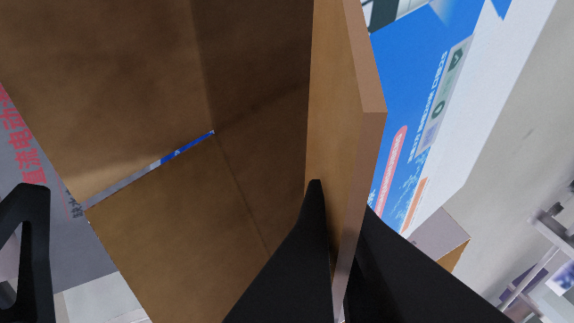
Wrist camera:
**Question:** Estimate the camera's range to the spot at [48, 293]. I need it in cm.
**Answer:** ~19.5 cm

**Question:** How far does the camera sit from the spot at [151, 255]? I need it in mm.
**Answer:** ~317 mm

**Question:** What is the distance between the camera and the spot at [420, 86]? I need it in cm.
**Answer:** ~26.8 cm

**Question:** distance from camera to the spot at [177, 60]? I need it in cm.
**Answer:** ~27.7 cm

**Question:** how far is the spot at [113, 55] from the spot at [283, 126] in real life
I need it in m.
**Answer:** ~0.170 m

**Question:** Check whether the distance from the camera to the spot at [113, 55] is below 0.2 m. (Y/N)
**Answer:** N

